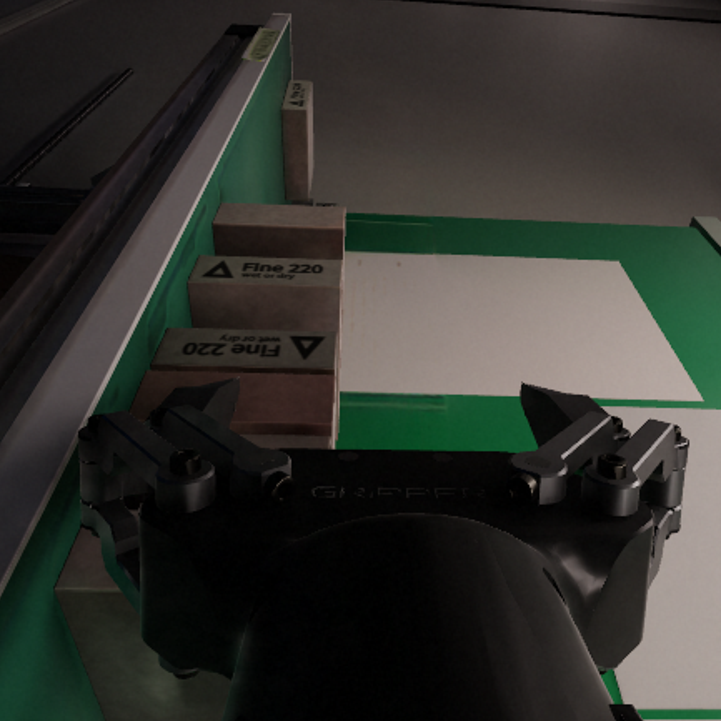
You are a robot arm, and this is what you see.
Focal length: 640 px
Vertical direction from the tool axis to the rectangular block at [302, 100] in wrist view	Up
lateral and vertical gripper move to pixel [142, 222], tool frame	Left: 9.9 cm and up: 5.3 cm
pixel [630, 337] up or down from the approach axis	Down
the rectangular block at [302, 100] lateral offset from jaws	Left: 6.0 cm
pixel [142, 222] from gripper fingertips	12.3 cm
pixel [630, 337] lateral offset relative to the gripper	Right: 23.3 cm
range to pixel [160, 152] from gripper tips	21.6 cm
